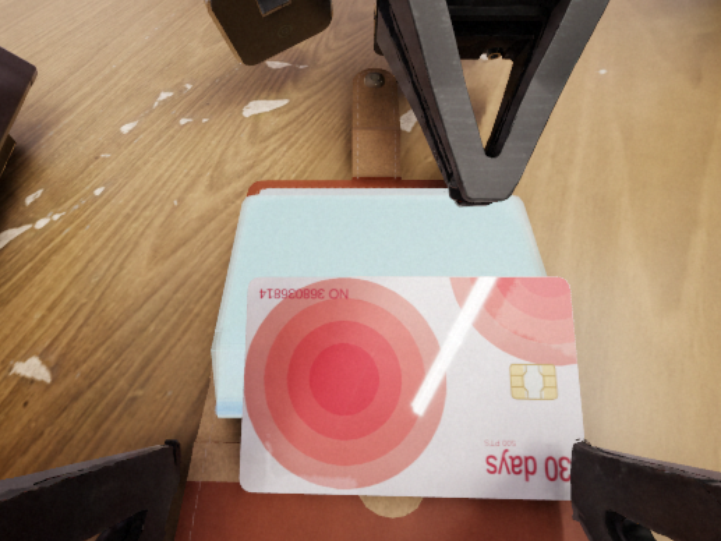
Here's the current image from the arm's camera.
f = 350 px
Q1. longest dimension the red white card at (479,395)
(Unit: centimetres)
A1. 8.5 cm

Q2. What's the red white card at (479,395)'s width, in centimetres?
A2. 5.4 cm

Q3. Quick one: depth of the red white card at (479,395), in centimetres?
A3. 8.8 cm

